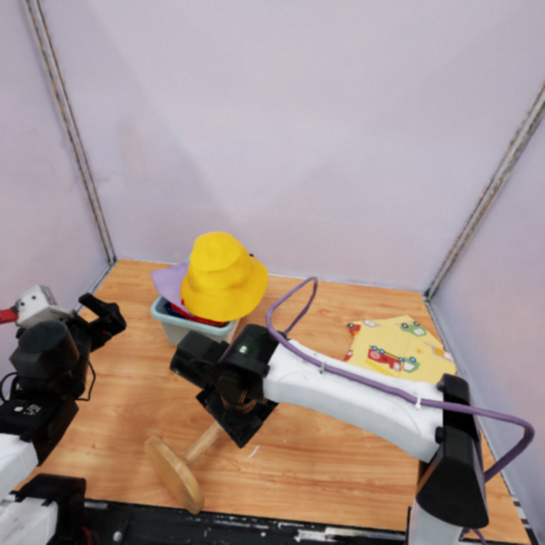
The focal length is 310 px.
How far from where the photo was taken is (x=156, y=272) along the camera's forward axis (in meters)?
0.804

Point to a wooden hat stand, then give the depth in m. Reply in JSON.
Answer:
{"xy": [159, 454], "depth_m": 0.516}

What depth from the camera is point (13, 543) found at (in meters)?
0.380

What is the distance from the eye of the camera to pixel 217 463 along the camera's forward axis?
25.19 inches

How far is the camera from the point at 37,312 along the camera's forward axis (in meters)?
0.471

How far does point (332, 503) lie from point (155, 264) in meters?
0.882

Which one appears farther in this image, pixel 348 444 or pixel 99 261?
pixel 99 261

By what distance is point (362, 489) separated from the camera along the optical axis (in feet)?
2.062

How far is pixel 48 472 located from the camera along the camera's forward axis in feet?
1.975

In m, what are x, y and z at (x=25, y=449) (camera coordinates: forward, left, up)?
(0.367, 0.296, -0.211)

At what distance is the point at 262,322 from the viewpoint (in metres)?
0.944

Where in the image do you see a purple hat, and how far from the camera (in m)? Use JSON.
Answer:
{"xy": [169, 281], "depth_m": 0.779}

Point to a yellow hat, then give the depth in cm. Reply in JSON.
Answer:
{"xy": [211, 273], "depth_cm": 70.6}

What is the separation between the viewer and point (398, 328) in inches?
37.90

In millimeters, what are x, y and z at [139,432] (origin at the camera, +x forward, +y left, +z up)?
(673, 292, -350)

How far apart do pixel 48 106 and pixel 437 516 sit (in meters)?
1.140

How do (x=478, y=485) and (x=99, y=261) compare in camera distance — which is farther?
(x=99, y=261)

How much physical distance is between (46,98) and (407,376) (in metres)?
1.202

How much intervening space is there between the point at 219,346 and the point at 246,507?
387mm

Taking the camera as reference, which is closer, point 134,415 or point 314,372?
point 314,372
